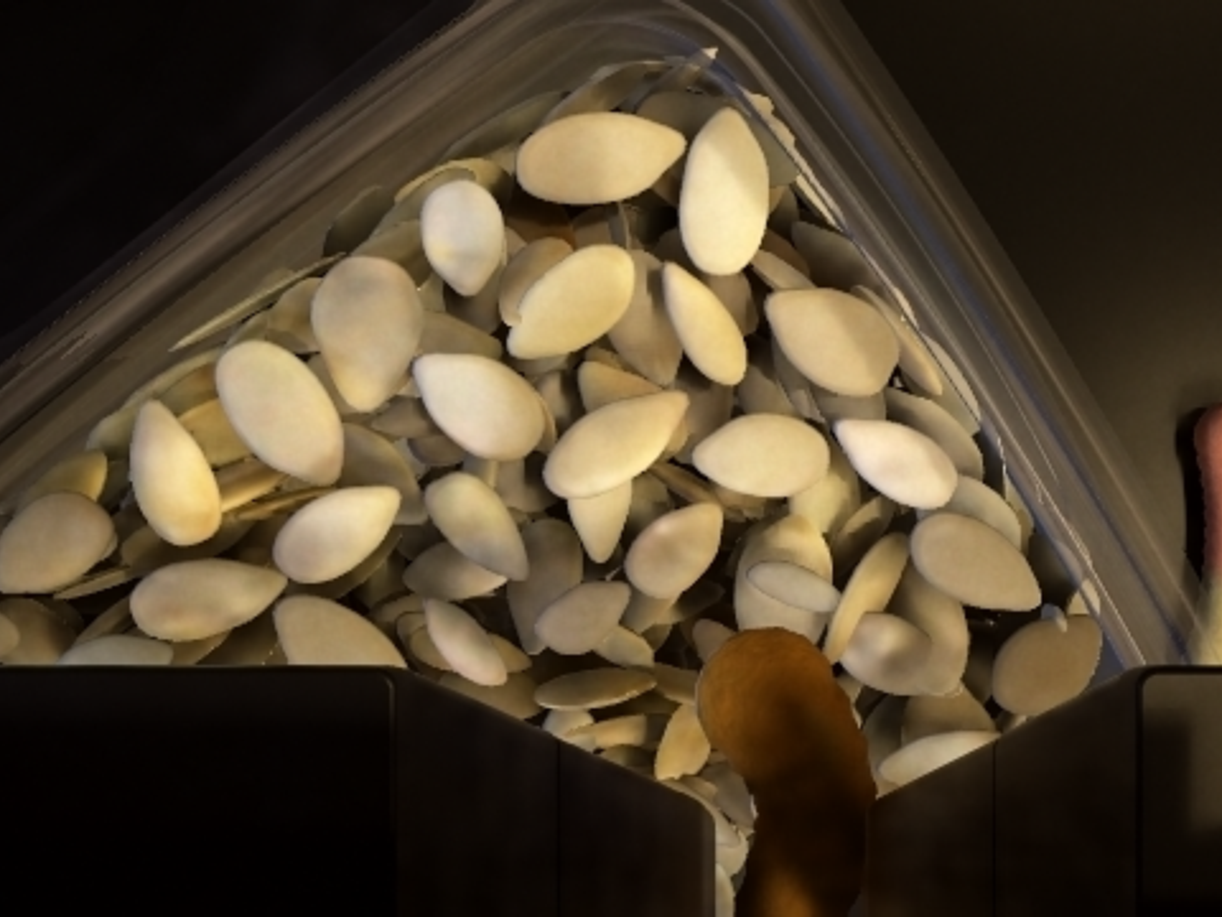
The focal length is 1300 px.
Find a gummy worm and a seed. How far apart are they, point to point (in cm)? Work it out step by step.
Gummy worm: at (744, 711), depth ≈ 10.4 cm
Seed: at (599, 149), depth ≈ 14.6 cm
Difference across the image ≈ 5.8 cm
Depth difference = 14.6 − 10.4 = 4.2 cm
Distance = √(difference across the image² + depth difference²) = √(5.8² + 4.2²) = 7.2 cm
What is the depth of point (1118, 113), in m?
0.200
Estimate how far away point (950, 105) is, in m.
0.199
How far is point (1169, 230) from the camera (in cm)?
20.7
